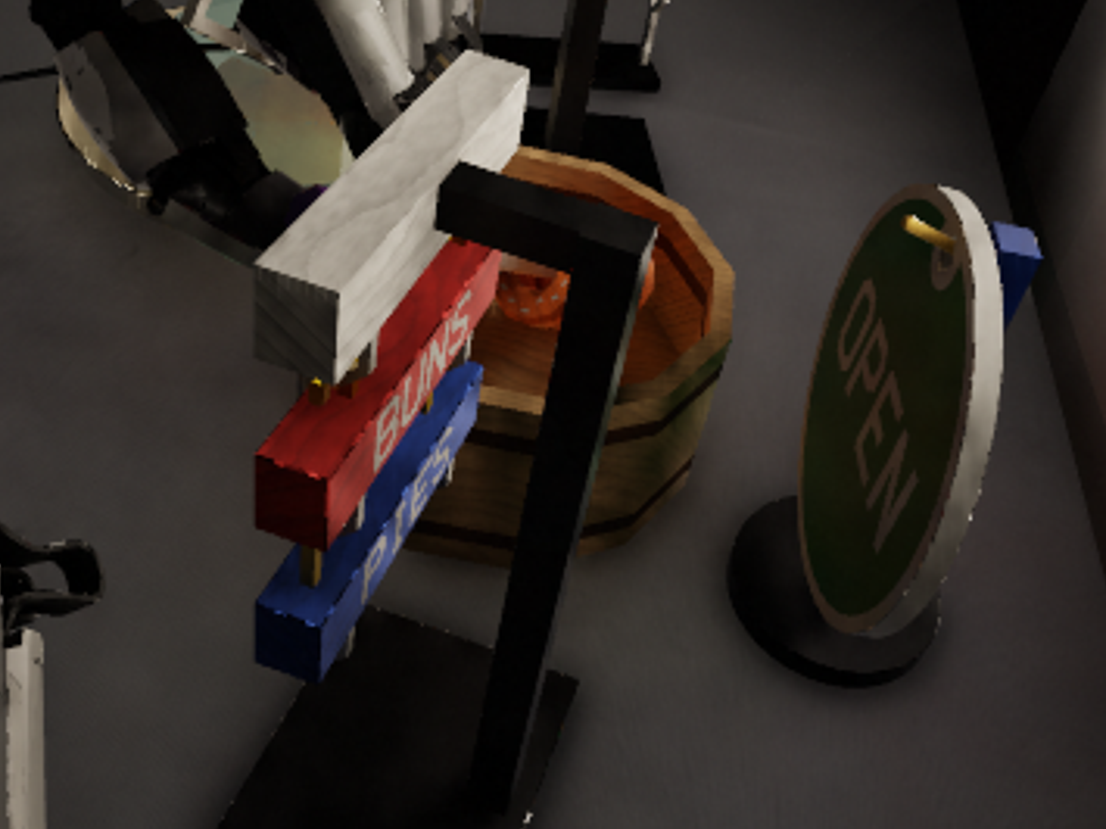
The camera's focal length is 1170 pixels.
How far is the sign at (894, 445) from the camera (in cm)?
33.5
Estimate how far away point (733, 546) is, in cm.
41.2
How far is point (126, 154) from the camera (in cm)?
33.2
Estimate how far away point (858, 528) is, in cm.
35.0
